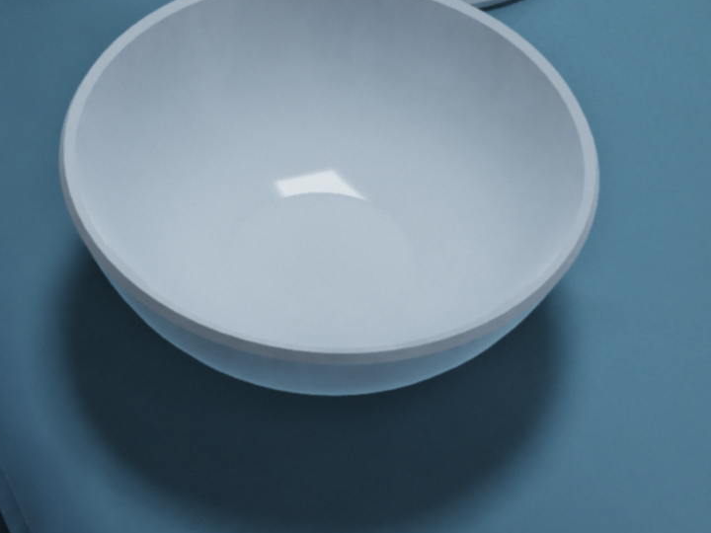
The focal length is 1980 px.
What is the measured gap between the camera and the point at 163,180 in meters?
0.39

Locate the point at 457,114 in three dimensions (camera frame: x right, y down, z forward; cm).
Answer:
(2.1, -3.1, 40.0)

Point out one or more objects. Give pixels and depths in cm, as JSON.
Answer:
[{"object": "white bowl", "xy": [284, 247], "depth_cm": 39.1}]

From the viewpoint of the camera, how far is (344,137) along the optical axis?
0.41 metres

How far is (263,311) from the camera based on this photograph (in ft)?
1.25

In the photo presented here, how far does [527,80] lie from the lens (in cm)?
38.7

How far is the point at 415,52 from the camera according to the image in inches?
15.78

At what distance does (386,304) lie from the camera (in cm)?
38.3

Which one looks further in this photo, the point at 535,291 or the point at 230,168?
the point at 230,168

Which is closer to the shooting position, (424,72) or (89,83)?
(89,83)

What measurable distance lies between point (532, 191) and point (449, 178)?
22 mm

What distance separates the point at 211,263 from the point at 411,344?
0.211 feet

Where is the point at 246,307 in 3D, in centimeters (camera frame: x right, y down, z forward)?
(-2.1, 0.8, 38.0)

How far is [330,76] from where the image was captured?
405mm

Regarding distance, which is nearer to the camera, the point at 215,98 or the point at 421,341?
the point at 421,341

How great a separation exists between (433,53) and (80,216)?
0.09m

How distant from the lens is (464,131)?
399 millimetres
